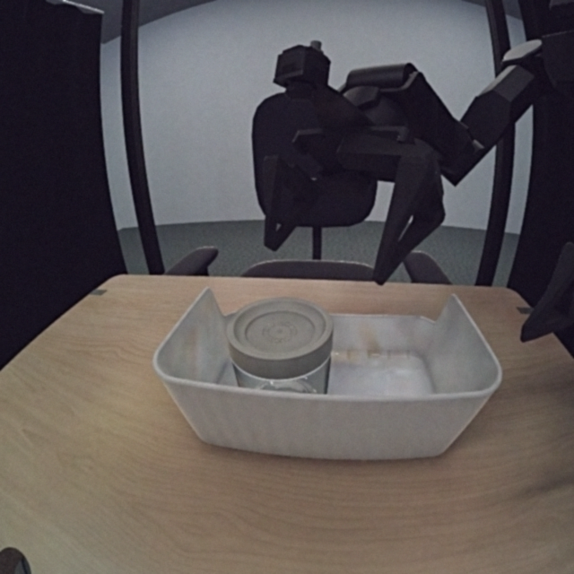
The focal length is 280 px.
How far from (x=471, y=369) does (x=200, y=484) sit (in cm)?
22.2

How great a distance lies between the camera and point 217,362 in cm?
26.7

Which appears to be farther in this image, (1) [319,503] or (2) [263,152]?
(2) [263,152]

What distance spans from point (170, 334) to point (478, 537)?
27.3 centimetres

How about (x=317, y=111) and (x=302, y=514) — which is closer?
(x=302, y=514)

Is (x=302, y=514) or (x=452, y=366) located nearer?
(x=302, y=514)

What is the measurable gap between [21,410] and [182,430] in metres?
0.224

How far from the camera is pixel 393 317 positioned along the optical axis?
0.272 meters

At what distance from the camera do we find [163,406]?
23.8 cm

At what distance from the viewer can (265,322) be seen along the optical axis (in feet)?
0.717

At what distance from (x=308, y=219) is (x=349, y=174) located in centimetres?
76.7

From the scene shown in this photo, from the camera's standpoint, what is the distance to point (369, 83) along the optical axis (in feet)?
0.633

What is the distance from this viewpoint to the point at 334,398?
0.451 feet

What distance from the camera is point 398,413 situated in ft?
0.459

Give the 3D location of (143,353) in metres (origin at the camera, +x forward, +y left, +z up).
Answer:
(0.308, 0.177, -0.082)

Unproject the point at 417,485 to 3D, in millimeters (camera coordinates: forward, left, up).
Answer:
(156, -97, -148)

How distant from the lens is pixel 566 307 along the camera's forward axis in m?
0.136
